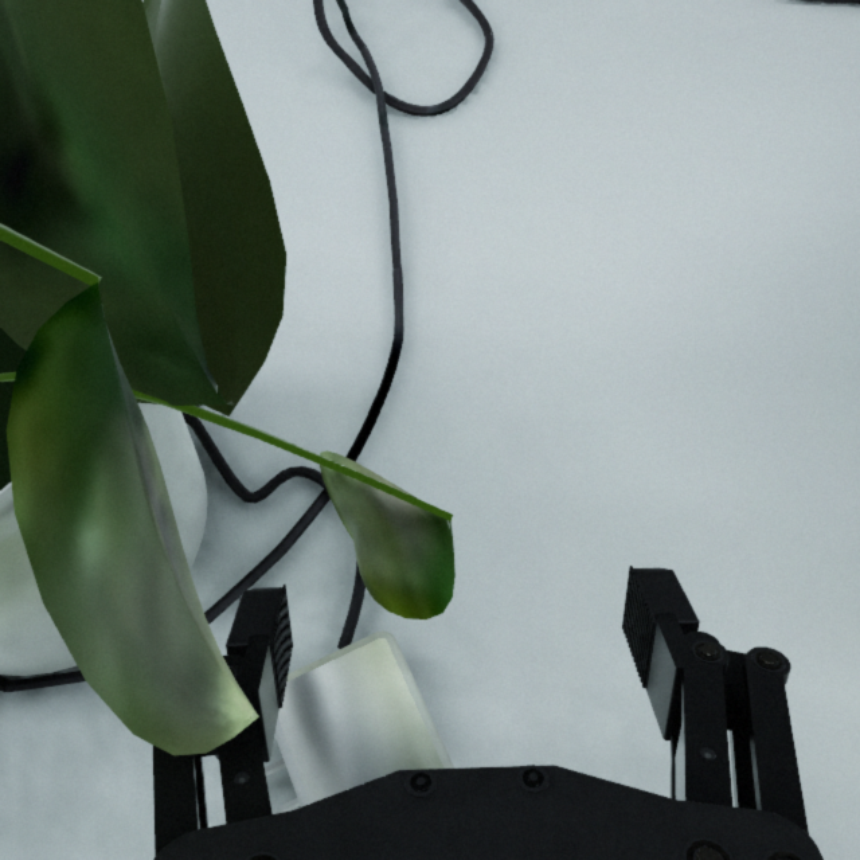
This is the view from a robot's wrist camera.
1. Tell me the sideways distance I'd have to cover to line up with the black cable @ [344, 10]. I need it in centimetres.
Around 4.2 cm to the left.
2. Relative to my gripper, is point [728, 16] on the left or the right?
Point [728, 16]? right.
3. camera to point [728, 16] distance pls
I need it in centimetres.
It's about 45.4 cm away.
4. Tell me how much farther the gripper must advance to line up with point [755, 277]. I need it in centimetres.
Roughly 21.5 cm ahead of the tips.
5. In this image, how far are the gripper's fingertips from point [273, 262]? I need it in centimetres.
It's 8.0 cm.
6. Alignment to point [755, 277], two components please: lateral and vertical. I need it in centimetres.
Slide 14.8 cm to the right and 0.3 cm up.
